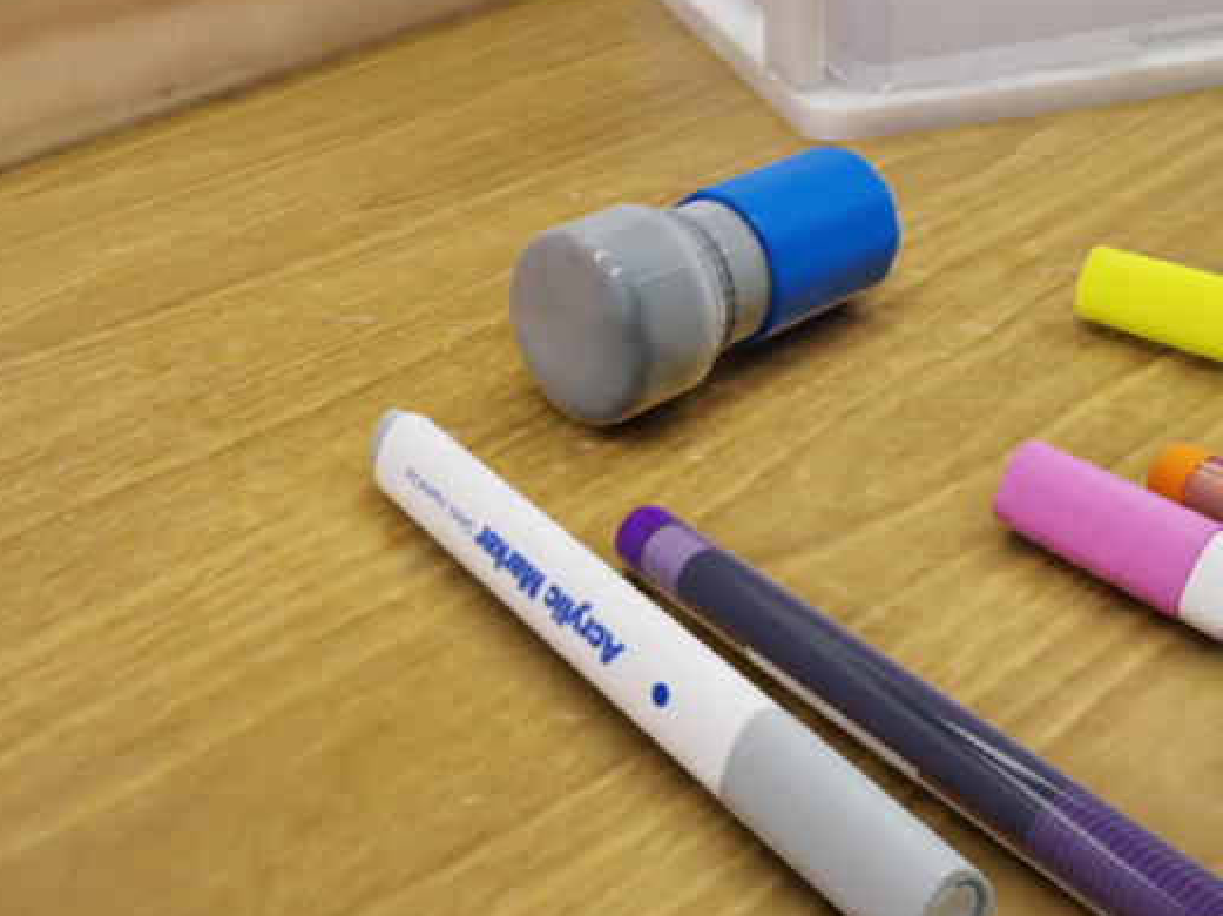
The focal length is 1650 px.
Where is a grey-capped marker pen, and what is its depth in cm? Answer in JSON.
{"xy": [663, 677], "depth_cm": 19.3}
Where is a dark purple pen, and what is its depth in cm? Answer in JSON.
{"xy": [923, 743], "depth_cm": 18.3}
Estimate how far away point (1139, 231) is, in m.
0.31
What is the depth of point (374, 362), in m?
0.30
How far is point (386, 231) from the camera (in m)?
0.35
